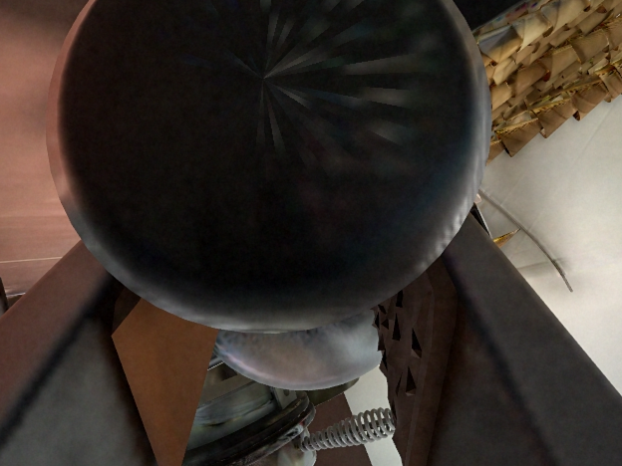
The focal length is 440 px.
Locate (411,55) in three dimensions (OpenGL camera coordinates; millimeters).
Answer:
(5, 9, -22)

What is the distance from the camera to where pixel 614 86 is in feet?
3.383

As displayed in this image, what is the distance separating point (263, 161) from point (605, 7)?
3.453ft

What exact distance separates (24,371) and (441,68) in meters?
0.031

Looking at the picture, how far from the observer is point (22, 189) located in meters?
0.166

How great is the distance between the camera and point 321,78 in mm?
22

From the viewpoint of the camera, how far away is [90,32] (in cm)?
2.2

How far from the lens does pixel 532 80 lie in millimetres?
949

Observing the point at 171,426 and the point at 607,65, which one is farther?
the point at 607,65

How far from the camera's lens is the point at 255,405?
53.0cm

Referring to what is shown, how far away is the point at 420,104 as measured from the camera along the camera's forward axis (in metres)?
0.021

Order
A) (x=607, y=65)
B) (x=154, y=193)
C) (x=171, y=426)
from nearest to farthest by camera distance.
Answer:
(x=154, y=193) → (x=171, y=426) → (x=607, y=65)

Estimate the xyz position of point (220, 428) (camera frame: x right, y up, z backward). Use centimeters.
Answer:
(-10.3, -22.4, -51.0)

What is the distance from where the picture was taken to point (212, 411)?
51.3 cm

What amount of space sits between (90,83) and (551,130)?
1.260 meters

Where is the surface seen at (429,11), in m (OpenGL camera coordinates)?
(0.006, 0.011, -0.022)

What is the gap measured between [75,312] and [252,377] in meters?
0.082

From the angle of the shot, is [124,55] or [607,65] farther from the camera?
[607,65]

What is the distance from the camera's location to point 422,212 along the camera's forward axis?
2.1 centimetres

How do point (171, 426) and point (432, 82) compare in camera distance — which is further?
point (171, 426)

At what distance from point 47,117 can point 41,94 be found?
0.378 ft

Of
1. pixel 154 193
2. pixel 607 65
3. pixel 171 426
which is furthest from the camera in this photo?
pixel 607 65
